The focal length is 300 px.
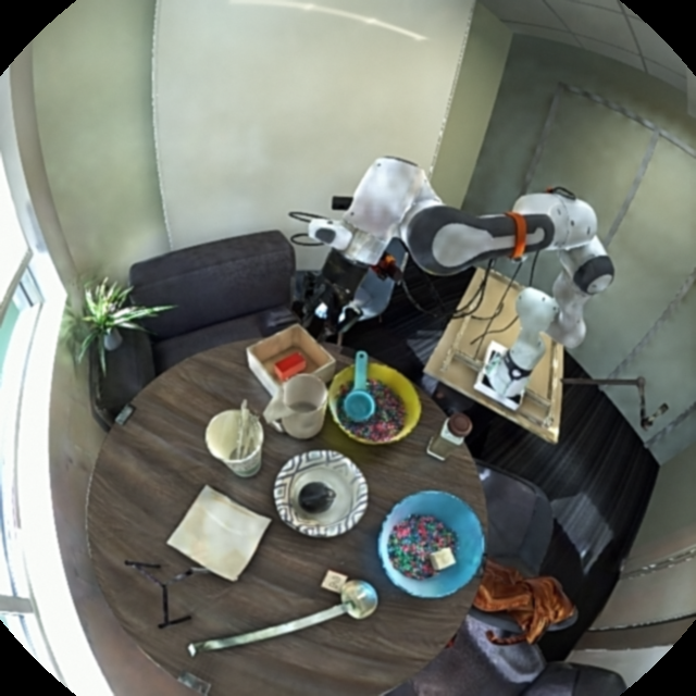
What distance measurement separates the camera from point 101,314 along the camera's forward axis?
1.007 m

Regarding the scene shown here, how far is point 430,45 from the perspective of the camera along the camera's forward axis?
1130mm

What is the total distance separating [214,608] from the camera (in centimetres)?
31.3

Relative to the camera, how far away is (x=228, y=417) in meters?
0.445

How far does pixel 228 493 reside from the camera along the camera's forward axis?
1.482 ft

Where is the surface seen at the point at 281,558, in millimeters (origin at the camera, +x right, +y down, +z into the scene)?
(-106, 333, 393)

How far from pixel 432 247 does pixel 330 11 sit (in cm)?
157.5

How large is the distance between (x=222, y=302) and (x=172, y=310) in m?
0.272

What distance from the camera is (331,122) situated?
4.387 feet

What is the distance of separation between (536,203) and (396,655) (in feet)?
2.510

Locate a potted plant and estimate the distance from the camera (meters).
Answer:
(102, 321), 1.028 meters

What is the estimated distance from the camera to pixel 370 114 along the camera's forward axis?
1395 millimetres

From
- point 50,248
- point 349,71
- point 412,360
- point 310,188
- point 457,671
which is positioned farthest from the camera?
point 412,360

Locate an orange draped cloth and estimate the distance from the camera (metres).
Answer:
(539,603), 0.469 metres

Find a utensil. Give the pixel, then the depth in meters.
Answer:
(358, 410), 0.581 meters

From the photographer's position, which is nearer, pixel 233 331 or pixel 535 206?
pixel 535 206

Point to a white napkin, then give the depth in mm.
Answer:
(208, 543), 370 mm

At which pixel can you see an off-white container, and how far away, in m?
[307,407], 0.585 m

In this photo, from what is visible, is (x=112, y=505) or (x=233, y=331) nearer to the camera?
(x=112, y=505)

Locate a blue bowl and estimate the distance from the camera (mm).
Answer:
[414, 505], 446 mm

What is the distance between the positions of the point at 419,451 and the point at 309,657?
0.428m

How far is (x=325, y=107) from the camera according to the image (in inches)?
49.30

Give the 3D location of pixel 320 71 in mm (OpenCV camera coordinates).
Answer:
(-139, -1390, 1076)
